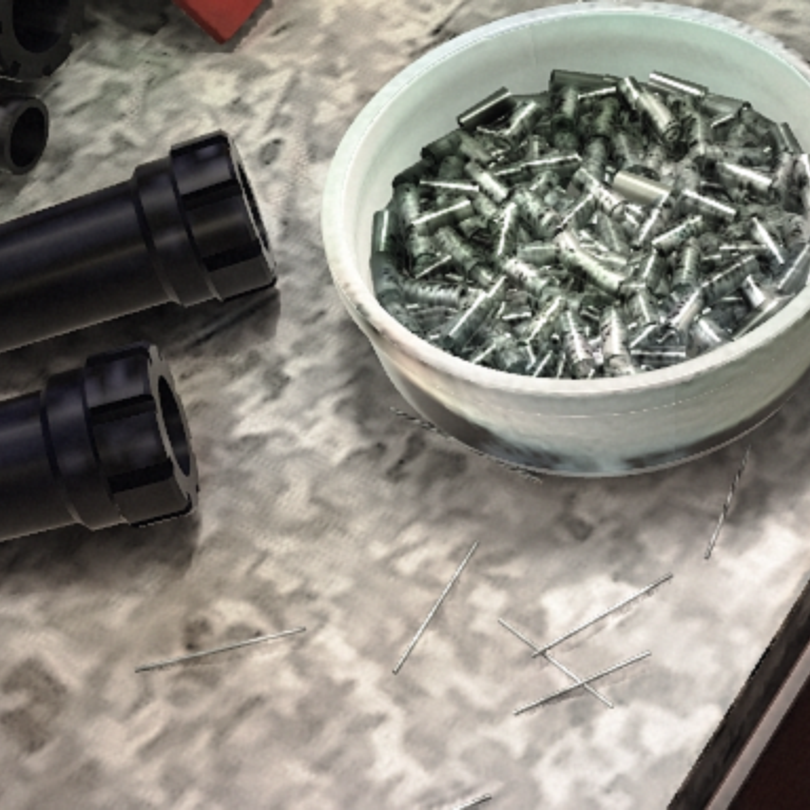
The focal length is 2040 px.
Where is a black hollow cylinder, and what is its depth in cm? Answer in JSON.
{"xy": [13, 121], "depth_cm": 32.1}
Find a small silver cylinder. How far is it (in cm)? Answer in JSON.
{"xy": [648, 104], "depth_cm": 29.9}
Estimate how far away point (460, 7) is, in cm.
34.5
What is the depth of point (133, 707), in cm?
26.5
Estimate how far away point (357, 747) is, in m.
0.258
